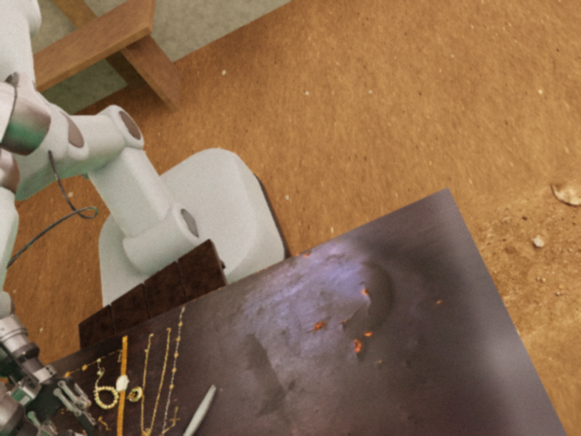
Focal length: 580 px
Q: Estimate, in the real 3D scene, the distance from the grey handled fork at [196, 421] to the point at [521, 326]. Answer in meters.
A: 0.90m
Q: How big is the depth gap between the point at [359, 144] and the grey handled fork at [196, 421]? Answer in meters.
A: 1.17m
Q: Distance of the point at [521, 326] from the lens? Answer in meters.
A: 1.43m
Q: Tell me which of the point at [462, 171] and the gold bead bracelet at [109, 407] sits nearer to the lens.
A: The gold bead bracelet at [109, 407]
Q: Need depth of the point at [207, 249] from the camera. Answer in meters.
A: 1.46m
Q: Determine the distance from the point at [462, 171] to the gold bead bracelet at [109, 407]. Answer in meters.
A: 1.24m
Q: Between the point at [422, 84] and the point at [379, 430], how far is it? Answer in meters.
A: 1.55m
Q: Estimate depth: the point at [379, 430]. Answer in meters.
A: 0.75m
